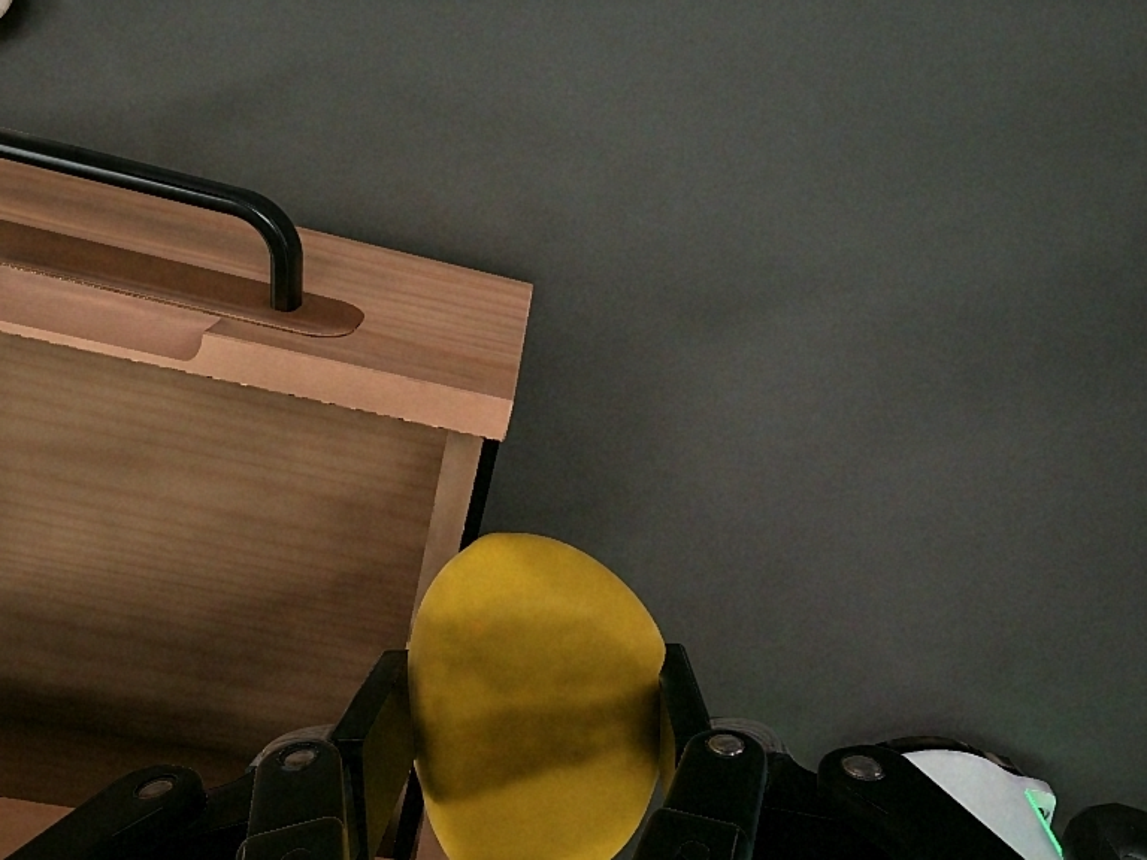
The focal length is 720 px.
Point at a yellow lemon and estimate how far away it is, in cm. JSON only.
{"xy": [498, 651], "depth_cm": 12.6}
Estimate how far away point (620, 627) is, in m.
0.13
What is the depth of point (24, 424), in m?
0.33
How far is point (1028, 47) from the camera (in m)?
0.32
